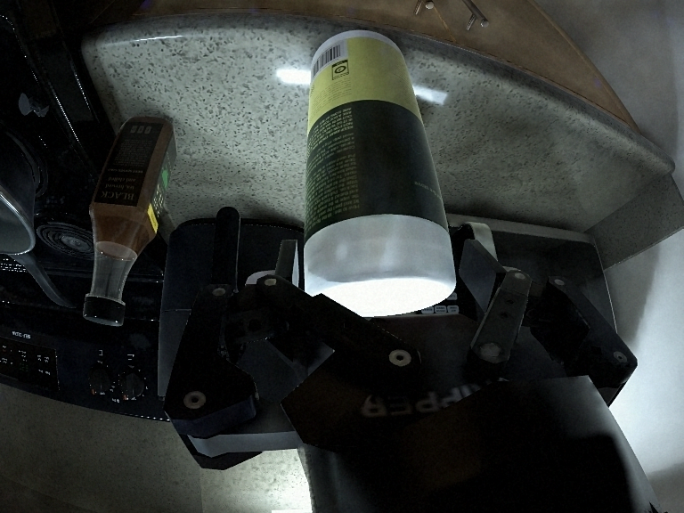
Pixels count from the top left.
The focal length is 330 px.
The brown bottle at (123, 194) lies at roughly 9.6 in from the camera.
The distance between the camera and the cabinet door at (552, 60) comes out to 16.2 in.
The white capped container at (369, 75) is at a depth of 7.5 in.
